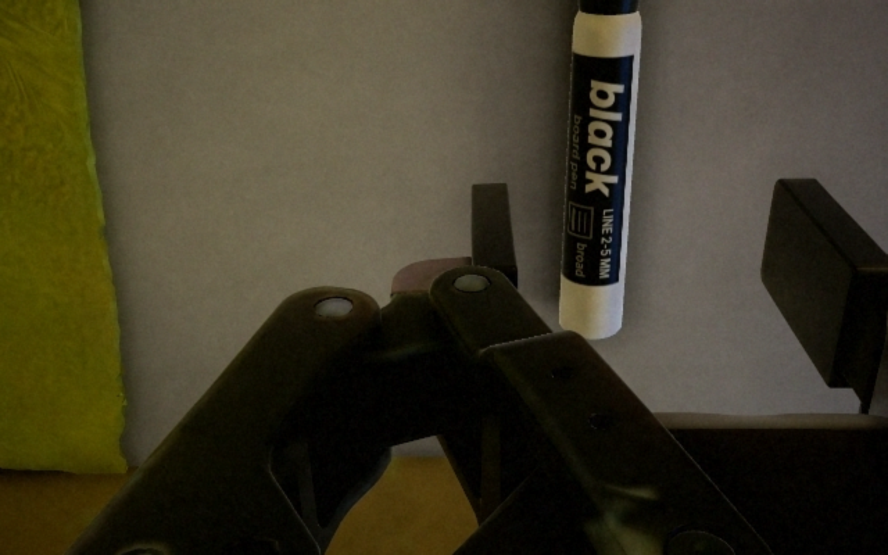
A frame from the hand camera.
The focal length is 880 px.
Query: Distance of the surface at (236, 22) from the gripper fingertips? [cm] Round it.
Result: 13
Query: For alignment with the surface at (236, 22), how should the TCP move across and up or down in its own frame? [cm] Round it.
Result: left 9, up 2
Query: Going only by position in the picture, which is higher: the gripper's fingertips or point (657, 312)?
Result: the gripper's fingertips
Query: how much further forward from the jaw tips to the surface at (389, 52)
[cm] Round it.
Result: 8
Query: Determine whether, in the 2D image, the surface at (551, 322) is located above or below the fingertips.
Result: below
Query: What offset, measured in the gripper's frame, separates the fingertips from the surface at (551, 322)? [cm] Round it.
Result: left 0, down 7, forward 8
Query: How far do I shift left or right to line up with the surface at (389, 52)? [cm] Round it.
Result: left 5
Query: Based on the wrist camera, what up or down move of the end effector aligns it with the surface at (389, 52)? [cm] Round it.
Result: up 1
